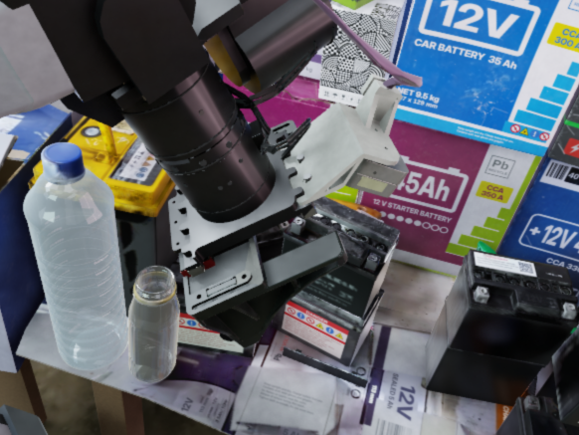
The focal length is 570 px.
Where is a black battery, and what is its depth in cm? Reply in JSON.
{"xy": [530, 319], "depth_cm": 57.0}
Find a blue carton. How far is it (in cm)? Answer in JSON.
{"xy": [513, 7], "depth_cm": 59.5}
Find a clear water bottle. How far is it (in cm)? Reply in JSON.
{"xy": [75, 218], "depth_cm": 49.6}
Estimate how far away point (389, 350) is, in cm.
72.4
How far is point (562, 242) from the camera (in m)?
0.777
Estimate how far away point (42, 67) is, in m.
0.223
